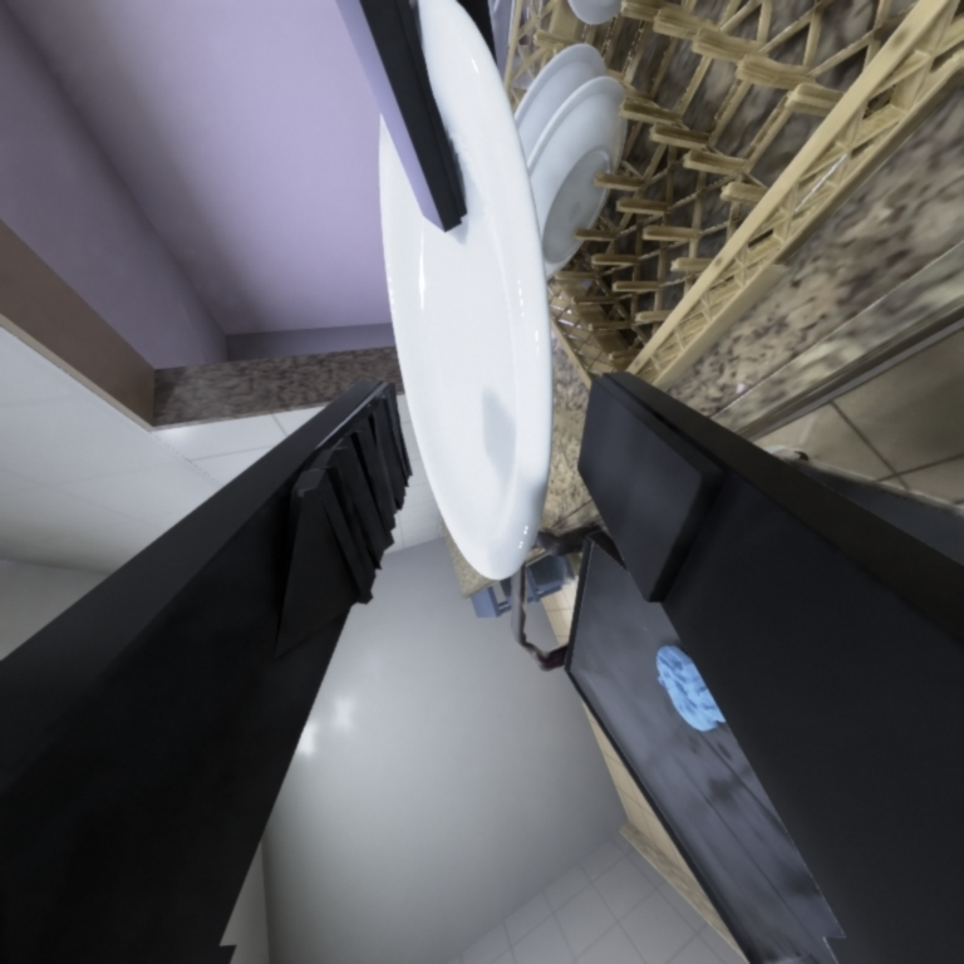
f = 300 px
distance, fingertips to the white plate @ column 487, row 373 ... 4.6 centimetres.
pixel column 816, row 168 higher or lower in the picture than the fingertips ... Higher.
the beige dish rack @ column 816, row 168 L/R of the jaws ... Right.
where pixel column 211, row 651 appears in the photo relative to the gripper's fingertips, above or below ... Below.
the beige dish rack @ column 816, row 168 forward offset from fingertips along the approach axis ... 21.1 centimetres.
